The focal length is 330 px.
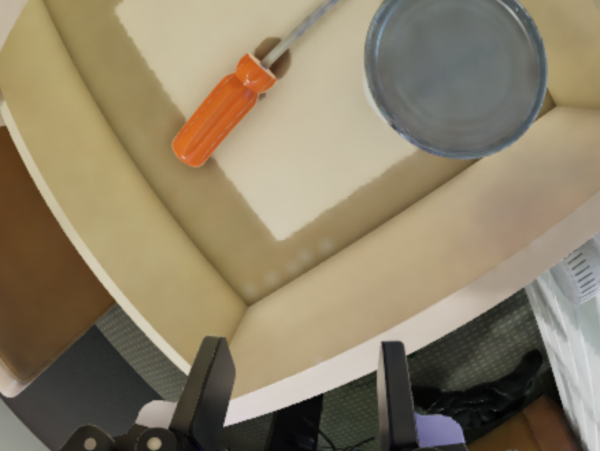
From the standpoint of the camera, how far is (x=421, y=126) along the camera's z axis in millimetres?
116

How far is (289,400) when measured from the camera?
165 mm

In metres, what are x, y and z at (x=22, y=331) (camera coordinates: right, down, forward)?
(-0.252, 0.097, 0.220)

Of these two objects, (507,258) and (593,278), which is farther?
(593,278)

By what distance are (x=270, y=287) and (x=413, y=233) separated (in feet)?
0.45

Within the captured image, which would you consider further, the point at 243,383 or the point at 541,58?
the point at 243,383

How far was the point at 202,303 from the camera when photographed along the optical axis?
0.25 metres

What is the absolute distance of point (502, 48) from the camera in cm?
10.0

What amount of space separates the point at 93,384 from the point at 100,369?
193 millimetres

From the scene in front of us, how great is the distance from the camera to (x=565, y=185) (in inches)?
4.73

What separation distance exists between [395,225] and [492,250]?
10.2 centimetres

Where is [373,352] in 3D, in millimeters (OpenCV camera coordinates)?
(32, 59, 144)

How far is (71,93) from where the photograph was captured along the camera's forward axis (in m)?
0.23

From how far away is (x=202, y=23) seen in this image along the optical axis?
0.21 m

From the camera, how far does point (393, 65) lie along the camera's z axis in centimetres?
11.0

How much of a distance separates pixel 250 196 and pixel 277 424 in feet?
1.43

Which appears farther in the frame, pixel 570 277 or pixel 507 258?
pixel 570 277

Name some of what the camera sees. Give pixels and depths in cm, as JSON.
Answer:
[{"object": "screwdriver", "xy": [214, 121], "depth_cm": 21.2}, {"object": "can", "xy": [489, 70], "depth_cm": 10.4}]
